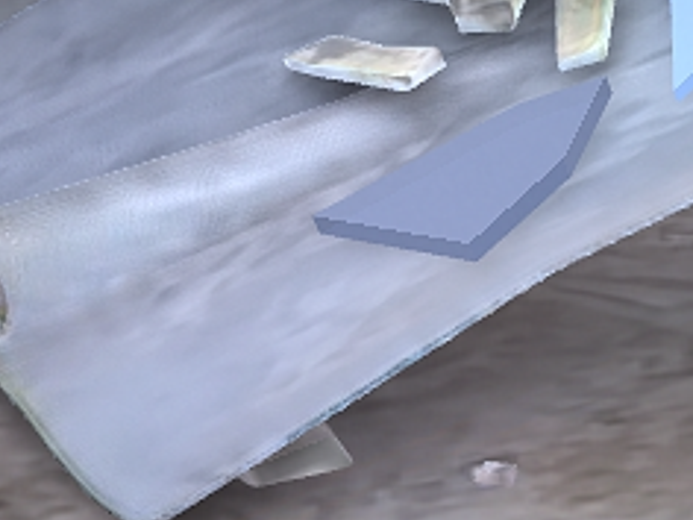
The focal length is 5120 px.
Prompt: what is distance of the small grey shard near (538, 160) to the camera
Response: About 1.167 m.

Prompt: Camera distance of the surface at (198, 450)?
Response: About 1.128 m.

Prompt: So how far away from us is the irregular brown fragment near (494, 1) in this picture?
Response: About 1.224 m.

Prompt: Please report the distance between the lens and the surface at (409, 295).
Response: About 1.149 m.

